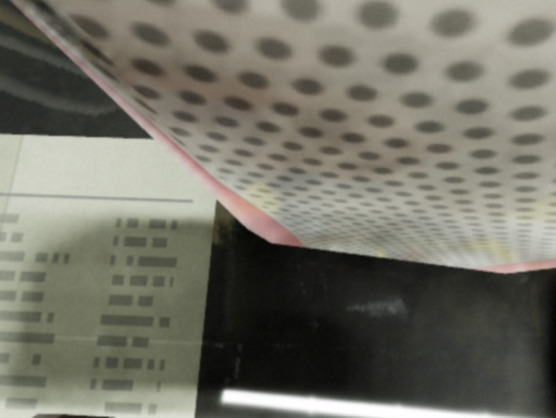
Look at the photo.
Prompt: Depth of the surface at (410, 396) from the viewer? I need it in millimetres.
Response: 114

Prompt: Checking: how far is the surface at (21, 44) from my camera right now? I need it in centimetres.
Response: 15.4

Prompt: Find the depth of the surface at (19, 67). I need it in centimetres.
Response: 15.2

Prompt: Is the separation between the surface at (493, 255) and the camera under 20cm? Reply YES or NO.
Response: YES

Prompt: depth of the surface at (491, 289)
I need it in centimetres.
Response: 11.6

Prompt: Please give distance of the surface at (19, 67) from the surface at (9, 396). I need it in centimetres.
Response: 11.3

